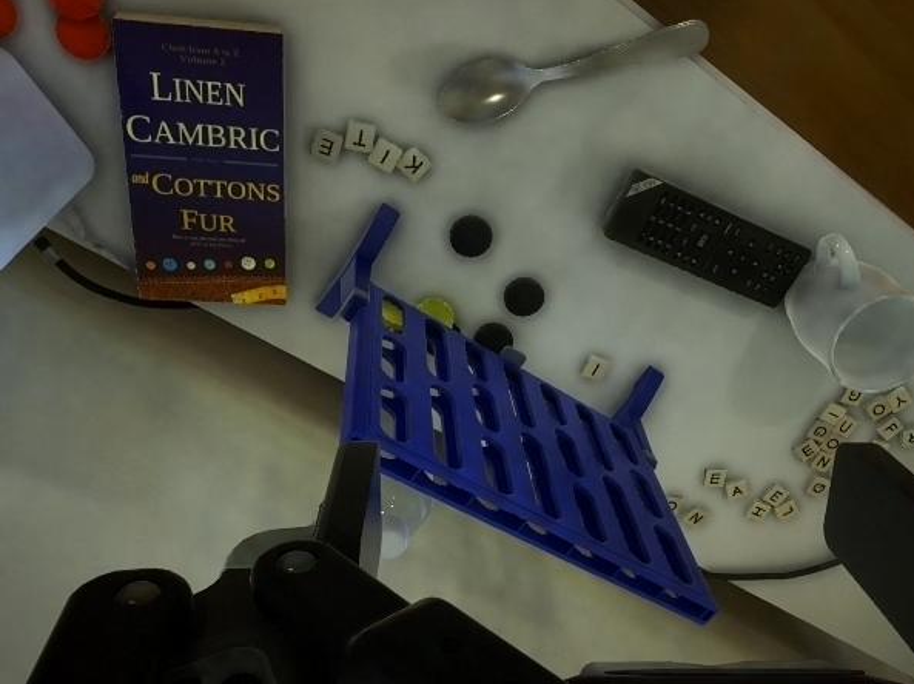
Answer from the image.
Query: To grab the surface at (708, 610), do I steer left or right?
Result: right
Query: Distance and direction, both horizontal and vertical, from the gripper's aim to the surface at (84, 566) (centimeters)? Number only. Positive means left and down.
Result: [22.9, 18.0]
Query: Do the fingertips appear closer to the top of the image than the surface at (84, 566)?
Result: yes
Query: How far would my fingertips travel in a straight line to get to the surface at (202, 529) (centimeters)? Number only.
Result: 43.1
